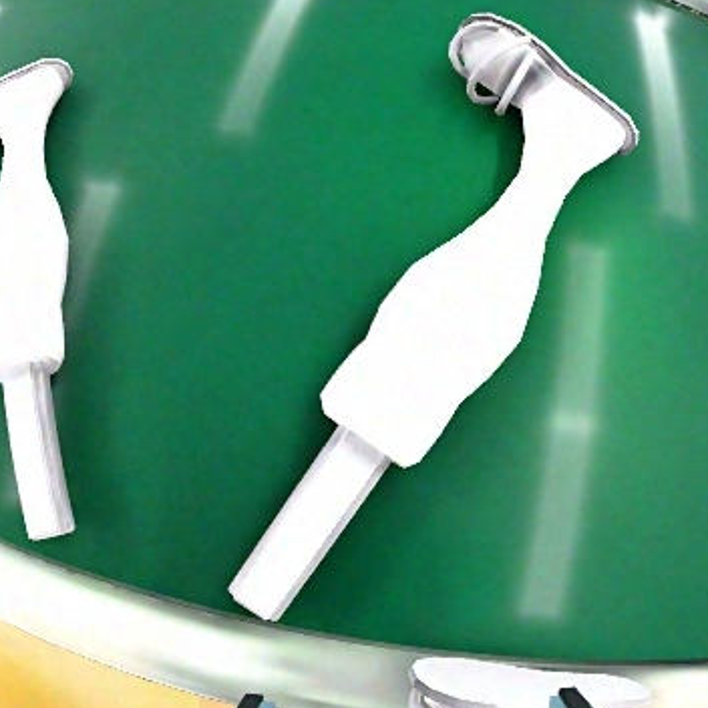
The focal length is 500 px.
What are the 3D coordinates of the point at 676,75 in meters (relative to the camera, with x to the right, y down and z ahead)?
(0.174, -0.163, 0.207)

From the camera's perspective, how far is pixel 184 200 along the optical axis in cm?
19.9

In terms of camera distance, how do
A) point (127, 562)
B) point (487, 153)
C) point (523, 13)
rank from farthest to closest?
1. point (523, 13)
2. point (487, 153)
3. point (127, 562)

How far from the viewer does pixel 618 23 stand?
8.50 inches

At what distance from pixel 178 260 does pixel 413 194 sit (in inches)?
3.86

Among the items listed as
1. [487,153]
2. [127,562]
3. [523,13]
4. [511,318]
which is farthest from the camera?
[523,13]

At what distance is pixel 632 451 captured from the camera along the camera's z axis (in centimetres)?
16.6

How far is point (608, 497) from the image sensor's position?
16.3 centimetres

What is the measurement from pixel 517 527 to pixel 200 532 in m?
0.116

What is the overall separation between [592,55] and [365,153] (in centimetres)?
14.0

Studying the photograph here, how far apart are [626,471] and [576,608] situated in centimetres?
5.6

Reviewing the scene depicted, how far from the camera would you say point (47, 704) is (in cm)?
14.8

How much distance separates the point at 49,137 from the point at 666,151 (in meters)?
0.311

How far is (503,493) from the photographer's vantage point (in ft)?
0.544

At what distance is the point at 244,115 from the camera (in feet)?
0.679

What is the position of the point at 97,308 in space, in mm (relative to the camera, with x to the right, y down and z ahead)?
(-108, -21, 190)

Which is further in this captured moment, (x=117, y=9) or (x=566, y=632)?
(x=117, y=9)

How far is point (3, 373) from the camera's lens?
159 mm

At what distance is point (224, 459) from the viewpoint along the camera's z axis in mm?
174

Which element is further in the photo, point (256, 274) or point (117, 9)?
point (117, 9)

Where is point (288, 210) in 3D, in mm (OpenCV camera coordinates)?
(-26, -58, 194)

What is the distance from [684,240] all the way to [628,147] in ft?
0.158

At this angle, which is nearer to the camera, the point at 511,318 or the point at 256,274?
the point at 511,318
